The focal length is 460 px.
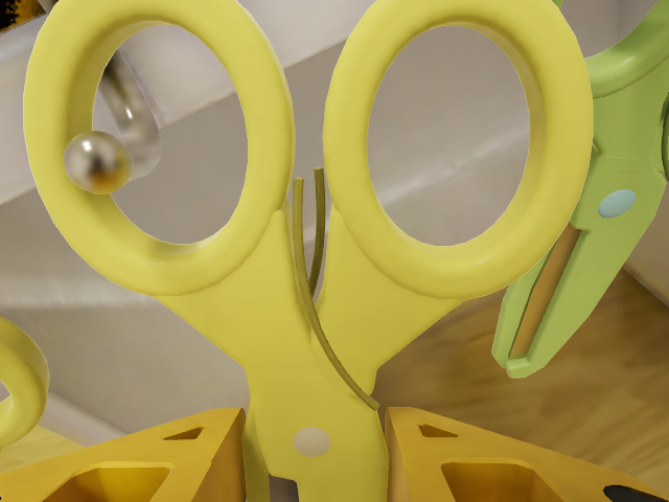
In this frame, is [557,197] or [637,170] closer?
[557,197]

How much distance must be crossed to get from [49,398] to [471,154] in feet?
0.829

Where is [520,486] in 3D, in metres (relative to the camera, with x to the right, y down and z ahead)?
(0.022, 0.028, 0.054)

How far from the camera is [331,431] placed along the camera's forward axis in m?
0.065

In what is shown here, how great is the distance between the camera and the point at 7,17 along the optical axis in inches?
2.40

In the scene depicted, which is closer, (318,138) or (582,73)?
(582,73)

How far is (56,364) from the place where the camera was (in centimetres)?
13.5

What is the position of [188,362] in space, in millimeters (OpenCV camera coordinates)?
(-73, 56, 232)

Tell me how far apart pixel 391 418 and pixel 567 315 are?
7.8 cm

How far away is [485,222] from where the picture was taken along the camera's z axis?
0.339 meters

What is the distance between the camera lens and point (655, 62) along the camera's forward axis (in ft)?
0.251

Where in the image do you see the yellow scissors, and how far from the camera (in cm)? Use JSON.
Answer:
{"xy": [370, 317], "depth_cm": 5.9}

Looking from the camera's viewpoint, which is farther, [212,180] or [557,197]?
[212,180]

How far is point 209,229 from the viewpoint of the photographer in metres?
0.259

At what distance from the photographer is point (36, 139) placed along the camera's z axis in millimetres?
51

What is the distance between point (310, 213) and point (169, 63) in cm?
20.4

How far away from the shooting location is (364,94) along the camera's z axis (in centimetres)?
4.9

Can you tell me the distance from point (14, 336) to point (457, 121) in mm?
247
